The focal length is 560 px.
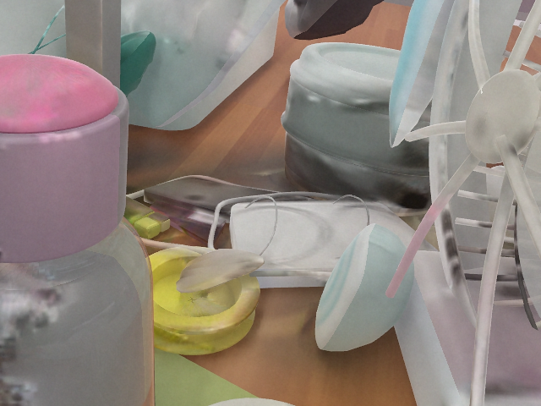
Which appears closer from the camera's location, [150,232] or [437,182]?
[437,182]

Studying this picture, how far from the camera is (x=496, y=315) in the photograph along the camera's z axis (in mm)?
250

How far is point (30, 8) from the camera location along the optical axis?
0.46 m

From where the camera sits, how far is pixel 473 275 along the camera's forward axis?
0.27 metres

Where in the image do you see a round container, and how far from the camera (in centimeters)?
(352, 74), 37.0 centimeters

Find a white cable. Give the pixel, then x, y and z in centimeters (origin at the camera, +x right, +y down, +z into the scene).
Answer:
[232,200], at (-2.5, -0.2, 37.1)

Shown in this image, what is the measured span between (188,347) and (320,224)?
5.21 inches

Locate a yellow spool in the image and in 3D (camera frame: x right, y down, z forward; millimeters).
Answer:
(223, 309), at (-24, 55, 287)

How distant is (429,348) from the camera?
238 millimetres

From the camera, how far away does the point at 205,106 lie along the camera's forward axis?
1.712 ft

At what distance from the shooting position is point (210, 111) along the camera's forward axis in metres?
0.54

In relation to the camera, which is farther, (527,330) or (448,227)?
(448,227)

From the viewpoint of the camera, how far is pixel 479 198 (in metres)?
0.28

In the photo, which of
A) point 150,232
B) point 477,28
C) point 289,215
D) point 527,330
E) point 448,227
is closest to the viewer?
point 477,28

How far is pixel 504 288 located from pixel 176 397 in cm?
16.1

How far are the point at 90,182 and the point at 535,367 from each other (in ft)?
0.61

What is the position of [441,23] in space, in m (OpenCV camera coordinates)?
(0.078, -0.082, 0.255)

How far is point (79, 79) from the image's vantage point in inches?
5.81

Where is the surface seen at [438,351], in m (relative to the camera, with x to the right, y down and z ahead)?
(0.070, 0.062, 0.233)

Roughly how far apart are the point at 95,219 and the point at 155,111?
0.28 meters
